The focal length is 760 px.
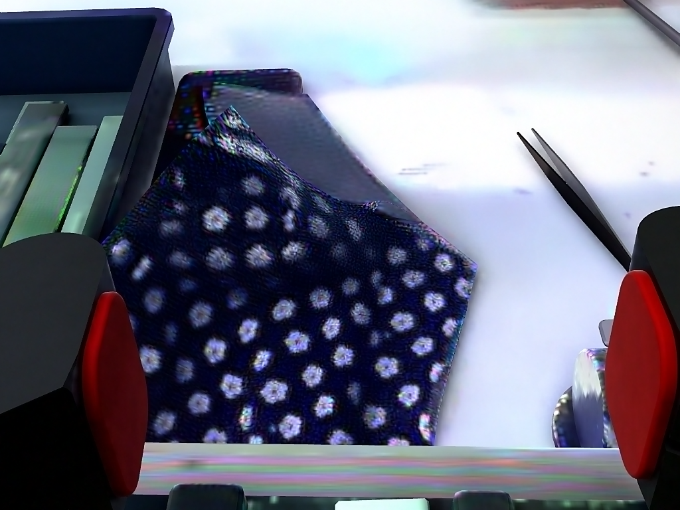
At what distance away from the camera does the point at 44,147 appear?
42.3cm

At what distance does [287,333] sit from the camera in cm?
32.8

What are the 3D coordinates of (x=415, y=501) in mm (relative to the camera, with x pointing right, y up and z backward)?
(19, -64, -196)

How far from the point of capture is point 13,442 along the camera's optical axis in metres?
0.117

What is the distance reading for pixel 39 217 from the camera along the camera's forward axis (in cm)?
38.6

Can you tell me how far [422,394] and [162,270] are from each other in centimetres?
11.9

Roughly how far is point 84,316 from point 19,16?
1.220ft

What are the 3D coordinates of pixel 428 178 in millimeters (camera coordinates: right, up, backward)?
(48, 41, -411)

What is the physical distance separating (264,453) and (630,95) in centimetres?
33.1

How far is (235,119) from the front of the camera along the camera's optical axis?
1.160ft

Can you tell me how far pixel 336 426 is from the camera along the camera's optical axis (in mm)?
304

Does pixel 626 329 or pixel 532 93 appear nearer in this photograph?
pixel 626 329

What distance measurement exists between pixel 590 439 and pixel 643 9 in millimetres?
335

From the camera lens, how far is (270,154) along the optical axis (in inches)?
14.28

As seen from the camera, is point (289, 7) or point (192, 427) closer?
point (192, 427)

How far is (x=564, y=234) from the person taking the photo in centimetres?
37.9

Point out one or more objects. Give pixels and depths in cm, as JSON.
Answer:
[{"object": "metal tweezers", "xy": [580, 194], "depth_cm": 38.9}]

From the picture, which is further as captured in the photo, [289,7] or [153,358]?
[289,7]
